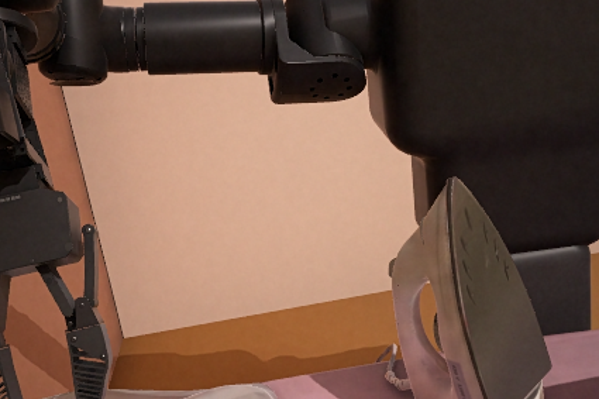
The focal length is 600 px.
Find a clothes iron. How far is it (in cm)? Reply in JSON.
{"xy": [478, 310], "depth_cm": 52.9}
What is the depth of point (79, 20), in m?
0.65
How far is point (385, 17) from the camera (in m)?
0.68
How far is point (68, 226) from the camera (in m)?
0.38
